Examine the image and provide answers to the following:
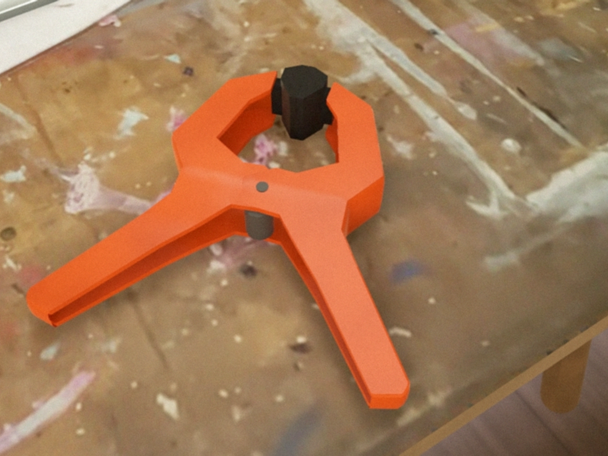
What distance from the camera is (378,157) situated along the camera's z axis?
300 millimetres

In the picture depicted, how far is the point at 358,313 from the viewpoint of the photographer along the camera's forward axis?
0.865 feet

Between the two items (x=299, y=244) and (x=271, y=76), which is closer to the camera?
(x=299, y=244)

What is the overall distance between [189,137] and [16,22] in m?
0.150

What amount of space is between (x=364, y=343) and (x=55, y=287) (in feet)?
0.380

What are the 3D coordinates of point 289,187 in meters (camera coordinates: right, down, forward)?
(-0.006, -0.016, 0.291)

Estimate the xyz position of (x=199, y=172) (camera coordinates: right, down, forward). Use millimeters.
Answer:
(-42, -23, 295)

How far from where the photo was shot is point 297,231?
0.282 meters

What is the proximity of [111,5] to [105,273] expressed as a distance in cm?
18.7

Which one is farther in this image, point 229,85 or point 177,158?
point 229,85

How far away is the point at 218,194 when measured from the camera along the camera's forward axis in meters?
0.290

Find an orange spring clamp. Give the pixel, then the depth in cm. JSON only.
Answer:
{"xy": [207, 144], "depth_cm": 30.4}

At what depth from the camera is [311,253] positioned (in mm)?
277

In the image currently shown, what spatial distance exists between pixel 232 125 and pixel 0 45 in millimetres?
137

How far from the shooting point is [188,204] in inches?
11.37

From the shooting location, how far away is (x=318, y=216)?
0.284 m

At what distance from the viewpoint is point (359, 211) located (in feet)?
0.976

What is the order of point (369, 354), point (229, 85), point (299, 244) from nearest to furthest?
1. point (369, 354)
2. point (299, 244)
3. point (229, 85)
